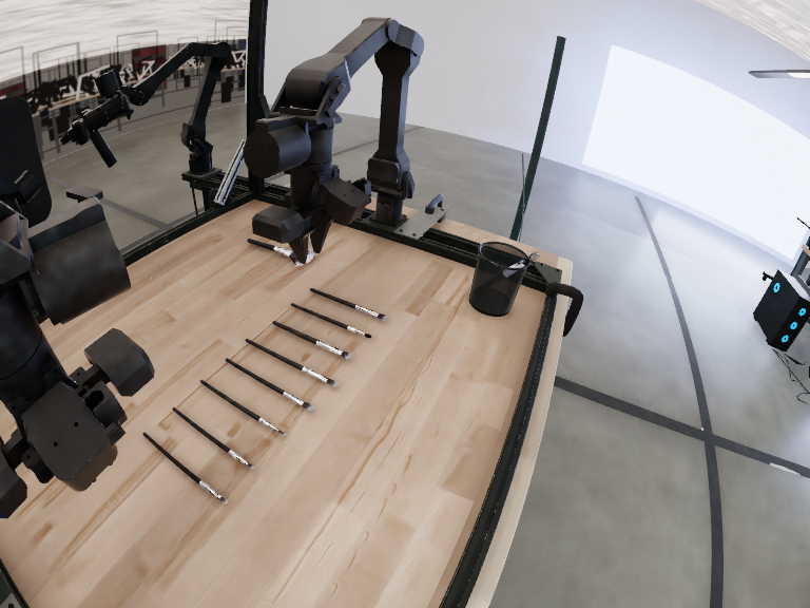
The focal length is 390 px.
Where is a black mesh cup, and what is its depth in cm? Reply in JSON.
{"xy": [490, 272], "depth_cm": 58.4}
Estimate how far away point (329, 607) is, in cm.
26.0
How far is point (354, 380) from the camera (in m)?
0.485
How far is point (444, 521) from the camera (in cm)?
34.4
